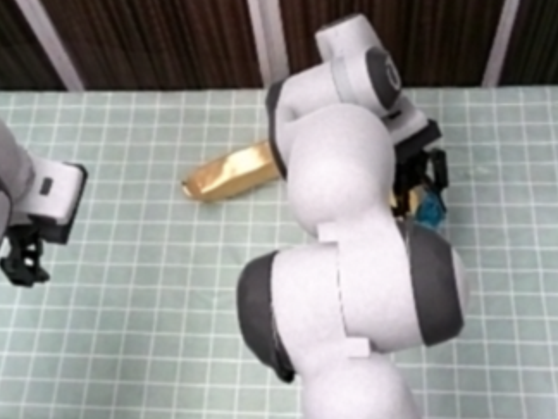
- What depth does the camera see the golden snack package at (223, 175) at?
- 140.2 centimetres.
- By what amount is the point at (312, 83) deeper than the point at (379, 166)?
- 27.8 centimetres.
- I need to know which of the point at (321, 37) and the point at (452, 318) is farther from the camera.
- The point at (321, 37).
- what depth is the point at (293, 304) at
- 75.3 centimetres.
- How far is the point at (28, 218) from me, looking through this camera?
- 91.4 centimetres.
- What's the depth to the point at (293, 309)?
- 75.2 centimetres.
- Find the distance between the golden snack package at (223, 175) and the point at (312, 83).
- 37.2 centimetres.
- Checking: how far is the point at (321, 37) from the point at (293, 309)?
- 50.5 centimetres.
